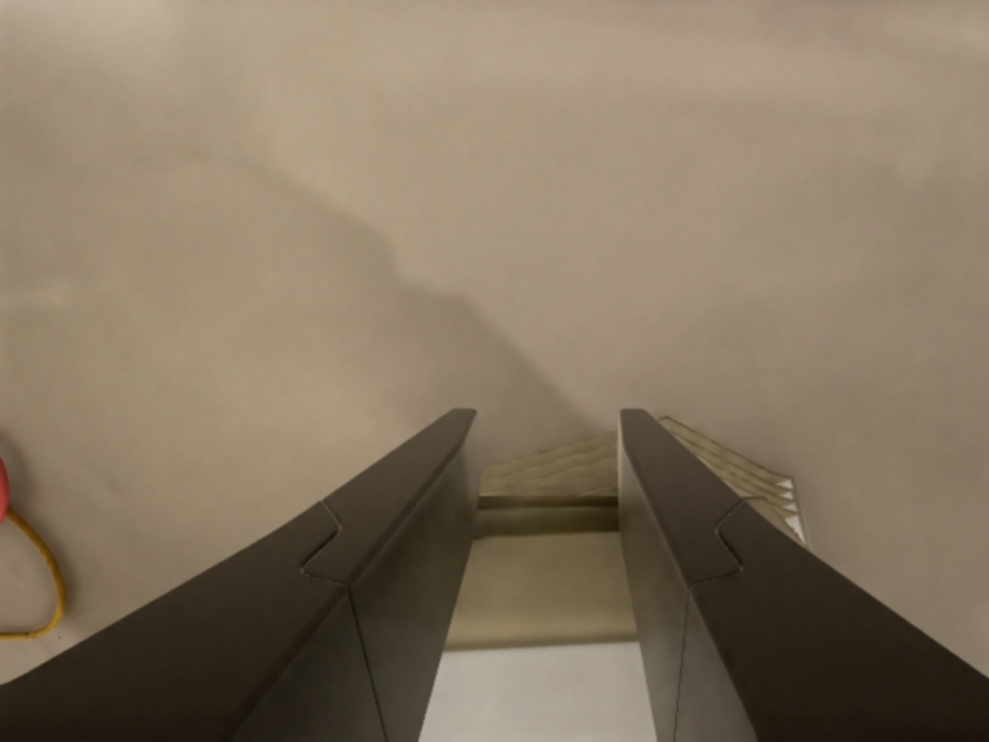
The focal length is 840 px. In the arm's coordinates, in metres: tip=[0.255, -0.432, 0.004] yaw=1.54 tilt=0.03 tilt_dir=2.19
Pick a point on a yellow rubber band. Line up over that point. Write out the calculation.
Yellow rubber band: pixel (19, 520)
Spot straight below the gripper: (552, 318)
Gap right in the picture ≈ -0.115 m
Gap up in the picture ≈ -0.048 m
Picture right, in the arm's axes = (cos(yaw), sin(yaw)) = (cos(1.54), sin(1.54)) = (0.031, 1.000)
Picture up, in the arm's axes = (-sin(yaw), cos(yaw)) = (-1.000, 0.031)
Move = gap right * picture right + gap up * picture up = -0.115 * (0.031, 1.000) + (-0.048) * (-1.000, 0.031) = (0.044, -0.116) m
Target = tip + move = (0.255, -0.432) + (0.044, -0.116) = (0.299, -0.548) m
Distance to move = sqrt(0.044^2 + (-0.116)^2) = 0.124 m
Lined up before moving (within 0.02 m)? 0.124 >= 0.02, so no
